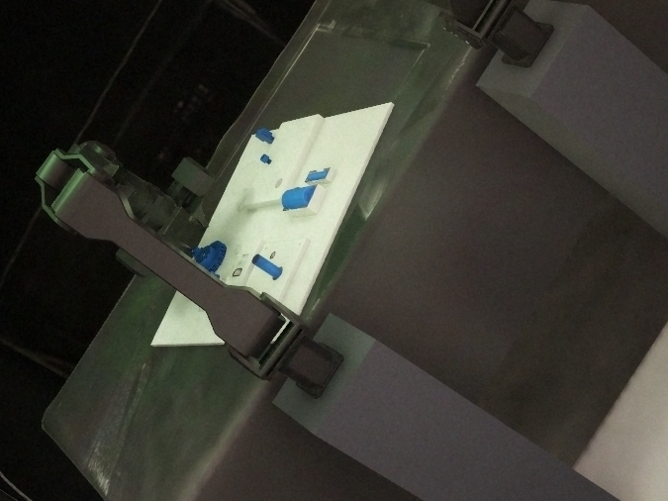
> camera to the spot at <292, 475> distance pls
It's about 7.1 feet away.
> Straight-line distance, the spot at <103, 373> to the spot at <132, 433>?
It's about 0.7 feet.
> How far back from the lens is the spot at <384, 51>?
Close to 7.8 feet.
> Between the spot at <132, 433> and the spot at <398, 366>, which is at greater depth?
The spot at <132, 433> lies farther out.
